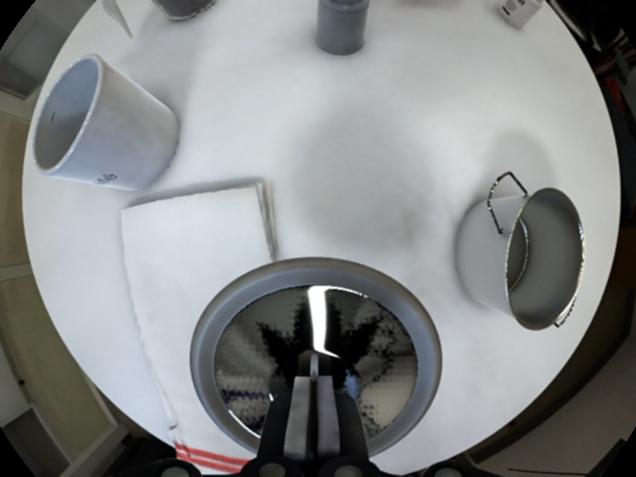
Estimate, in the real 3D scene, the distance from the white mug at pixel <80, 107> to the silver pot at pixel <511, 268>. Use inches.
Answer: About 15.3 in apart.
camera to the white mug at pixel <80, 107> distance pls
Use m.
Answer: About 0.118 m from the camera.
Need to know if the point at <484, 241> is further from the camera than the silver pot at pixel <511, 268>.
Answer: No.
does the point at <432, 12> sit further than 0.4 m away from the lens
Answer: No.
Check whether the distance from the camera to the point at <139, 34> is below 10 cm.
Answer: No.
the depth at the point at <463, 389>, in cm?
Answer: The camera is 18.9 cm from the point at <463, 389>.
